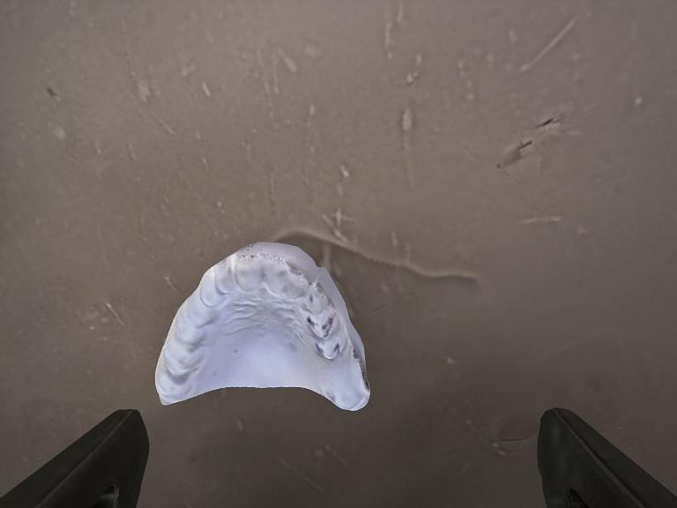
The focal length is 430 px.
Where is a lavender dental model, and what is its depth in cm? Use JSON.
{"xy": [267, 315], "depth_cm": 14.7}
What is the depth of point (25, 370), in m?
0.169
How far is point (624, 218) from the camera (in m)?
0.150
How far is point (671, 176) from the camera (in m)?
0.147
